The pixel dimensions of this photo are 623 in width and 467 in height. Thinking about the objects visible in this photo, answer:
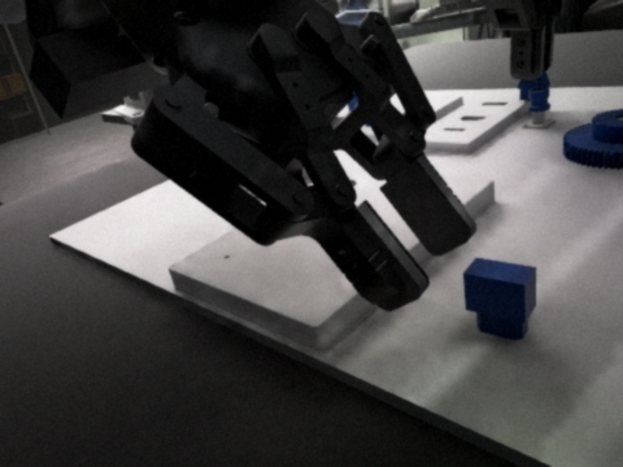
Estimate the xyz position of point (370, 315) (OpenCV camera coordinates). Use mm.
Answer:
(25, 35, 224)

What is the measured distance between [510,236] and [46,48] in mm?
227

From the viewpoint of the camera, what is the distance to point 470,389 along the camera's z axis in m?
0.178

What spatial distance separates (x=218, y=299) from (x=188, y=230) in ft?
0.363

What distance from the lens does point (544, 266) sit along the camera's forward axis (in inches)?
9.24

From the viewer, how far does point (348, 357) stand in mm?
203

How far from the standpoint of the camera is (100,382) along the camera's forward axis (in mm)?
225

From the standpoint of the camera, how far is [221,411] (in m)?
0.197

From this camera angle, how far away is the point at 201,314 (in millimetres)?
259

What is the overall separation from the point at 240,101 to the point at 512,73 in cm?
30.5

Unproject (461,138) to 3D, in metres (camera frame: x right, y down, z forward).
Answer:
(0.105, -0.067, 0.380)

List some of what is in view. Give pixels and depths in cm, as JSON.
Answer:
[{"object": "small blue block", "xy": [501, 288], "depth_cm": 18.6}, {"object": "large blue gear", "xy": [609, 152], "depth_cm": 30.7}]

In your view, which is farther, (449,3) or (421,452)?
(449,3)

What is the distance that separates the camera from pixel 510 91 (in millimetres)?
495

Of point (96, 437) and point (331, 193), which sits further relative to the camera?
point (96, 437)

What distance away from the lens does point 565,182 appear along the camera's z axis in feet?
1.001

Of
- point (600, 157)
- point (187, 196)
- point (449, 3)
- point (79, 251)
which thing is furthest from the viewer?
point (449, 3)

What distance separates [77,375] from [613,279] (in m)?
0.231
